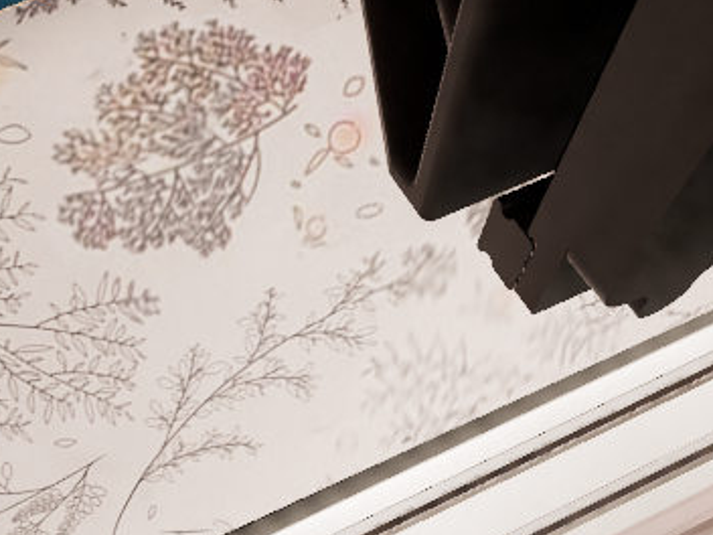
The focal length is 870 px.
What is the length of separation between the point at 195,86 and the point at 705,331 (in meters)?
0.193

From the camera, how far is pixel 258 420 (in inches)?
9.92

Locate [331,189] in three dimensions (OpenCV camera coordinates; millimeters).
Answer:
(-9, -21, 247)

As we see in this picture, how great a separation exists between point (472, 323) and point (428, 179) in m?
0.177

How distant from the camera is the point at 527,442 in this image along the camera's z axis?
305 millimetres

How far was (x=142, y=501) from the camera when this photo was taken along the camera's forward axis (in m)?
0.242

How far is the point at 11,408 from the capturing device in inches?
8.70

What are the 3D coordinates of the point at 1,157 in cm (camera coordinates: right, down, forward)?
(-8.9, -2.8, 20.8)

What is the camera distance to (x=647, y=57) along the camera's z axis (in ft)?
0.220

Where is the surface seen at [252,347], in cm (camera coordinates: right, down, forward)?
(-3.1, 2.3, 24.7)

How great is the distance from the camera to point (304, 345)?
0.831 ft

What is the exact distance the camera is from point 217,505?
9.93 inches

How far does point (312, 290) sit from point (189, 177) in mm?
49

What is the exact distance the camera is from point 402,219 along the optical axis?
25.8cm

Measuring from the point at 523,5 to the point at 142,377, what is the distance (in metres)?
0.177

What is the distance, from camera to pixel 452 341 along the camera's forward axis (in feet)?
0.897
